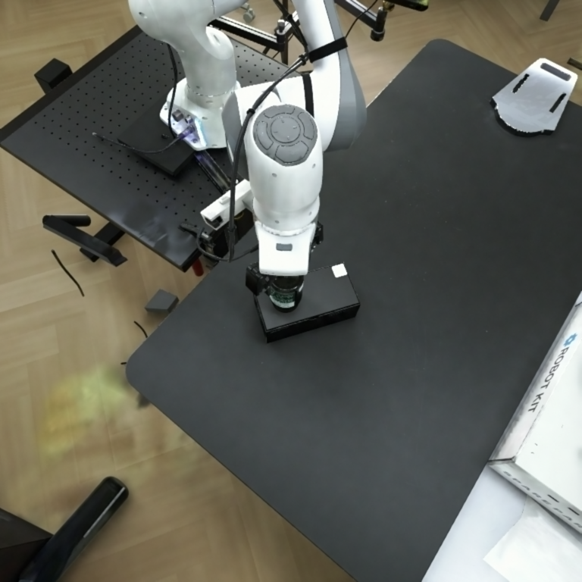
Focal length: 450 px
Query: Let me know the depth of the slotted plate seen at (522, 117). In m, please. Round it.
Result: 1.18 m.
Query: What's the camera depth reading for the black box seen at (279, 332)? In m, please. Round it.
Result: 0.89 m.
Query: Depth of the long black bar seen at (91, 514) minus depth of the spot at pixel (115, 158)? In m, please. Round it.
Result: 0.25 m.
Query: Nearer to camera: the spot at pixel (352, 59), or the spot at pixel (14, 416)?
Result: The spot at pixel (14, 416).
Query: Looking at this photo, would you say the spot at pixel (375, 349) is nearer to the camera than the spot at pixel (16, 412)? (Y/N)
Result: Y.
Query: Straight-line distance, the black box seen at (279, 332) to the spot at pixel (352, 59)? In m, please. Round it.
Result: 1.96 m.
Query: Give me the depth of the spot at pixel (476, 328). In m, please. Round it.
Result: 0.96 m.
Query: Range to the spot at pixel (208, 388)? In m, please. Round it.
Result: 0.90 m.
